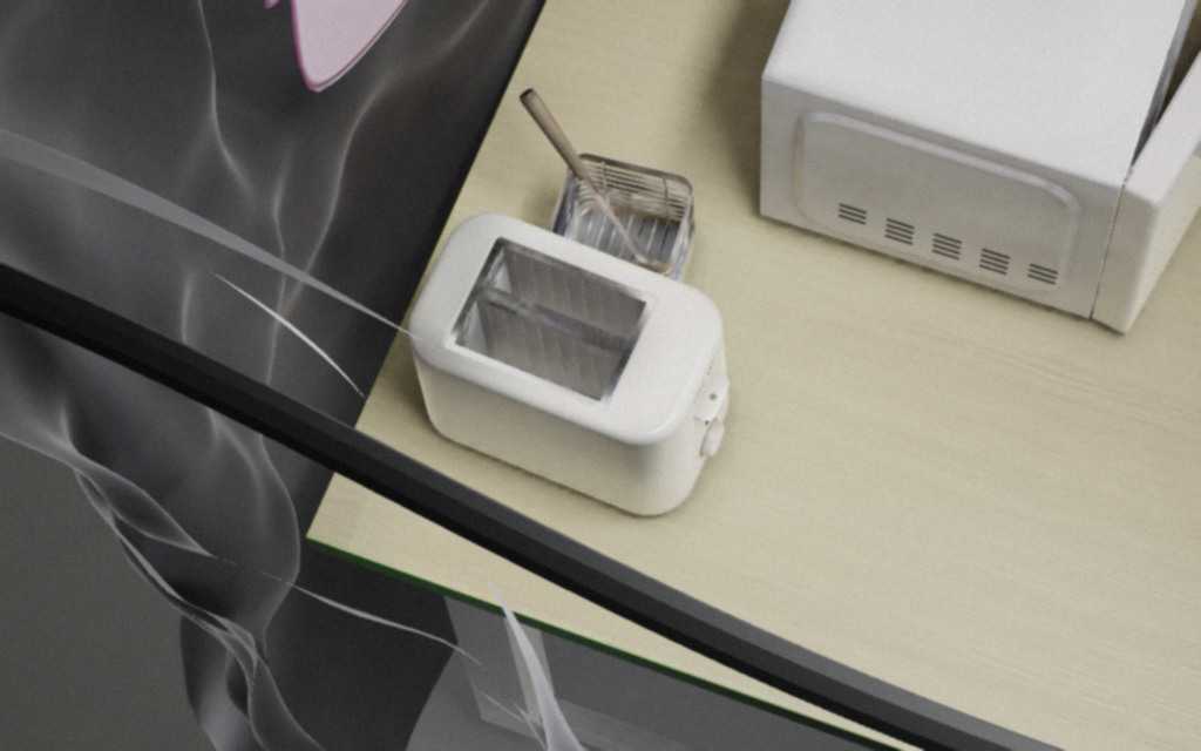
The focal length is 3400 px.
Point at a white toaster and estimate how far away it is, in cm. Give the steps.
Position in the image: (584, 359)
Edges: (416, 301), (722, 423)
Size in pixels = sqrt((722 - 416)**2 + (423 - 301)**2) = 329 px
Physical size ~ 25.1 cm
Depth = focal length * physical size / size in pixels = 3400 * 25.1 / 329 = 259.4 cm
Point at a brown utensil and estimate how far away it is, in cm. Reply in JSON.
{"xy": [582, 173], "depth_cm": 255.5}
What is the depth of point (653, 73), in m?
2.70
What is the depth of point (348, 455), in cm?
123.4
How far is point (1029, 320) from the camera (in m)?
2.60
